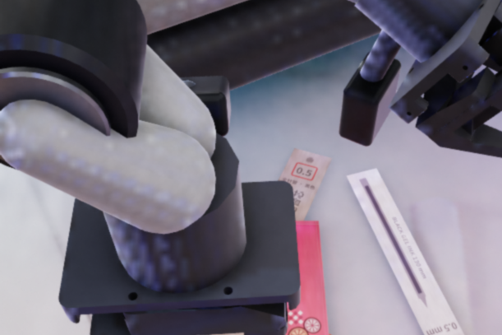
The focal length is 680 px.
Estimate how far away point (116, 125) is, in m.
0.214
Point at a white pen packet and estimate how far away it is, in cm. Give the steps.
Location: (387, 218)
Opposite edges: (392, 270), (422, 255)
Apparent size = sqrt((422 - 392)^2 + (270 - 255)^2) = 34 px
Real size: about 2.7 cm
Distance from the camera = focal length * real size / apparent size = 680 * 2.7 / 34 = 54.0 cm
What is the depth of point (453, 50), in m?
0.308
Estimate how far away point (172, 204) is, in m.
0.238
